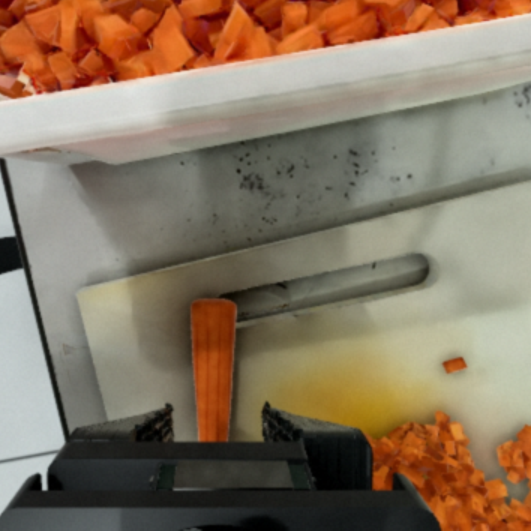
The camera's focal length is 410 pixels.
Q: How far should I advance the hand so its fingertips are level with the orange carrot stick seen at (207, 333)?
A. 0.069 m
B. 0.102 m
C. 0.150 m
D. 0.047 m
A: D
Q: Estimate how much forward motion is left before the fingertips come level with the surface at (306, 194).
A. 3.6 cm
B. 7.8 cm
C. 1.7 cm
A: B
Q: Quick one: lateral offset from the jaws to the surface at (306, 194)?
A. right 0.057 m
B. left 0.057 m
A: A
